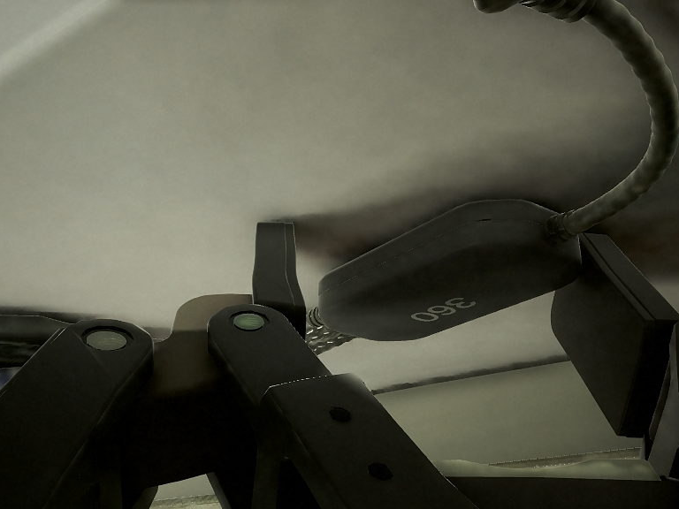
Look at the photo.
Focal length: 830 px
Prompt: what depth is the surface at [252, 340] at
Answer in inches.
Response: 4.4

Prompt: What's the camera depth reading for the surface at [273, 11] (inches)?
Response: 3.9

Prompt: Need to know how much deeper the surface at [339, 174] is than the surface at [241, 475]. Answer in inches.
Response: 0.9

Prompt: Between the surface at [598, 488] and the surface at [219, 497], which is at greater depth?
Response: surface at [219, 497]

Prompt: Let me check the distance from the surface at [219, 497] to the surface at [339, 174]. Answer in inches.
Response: 2.2

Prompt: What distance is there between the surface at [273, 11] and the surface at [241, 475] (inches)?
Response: 2.5

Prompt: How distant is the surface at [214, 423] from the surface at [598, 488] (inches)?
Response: 2.0

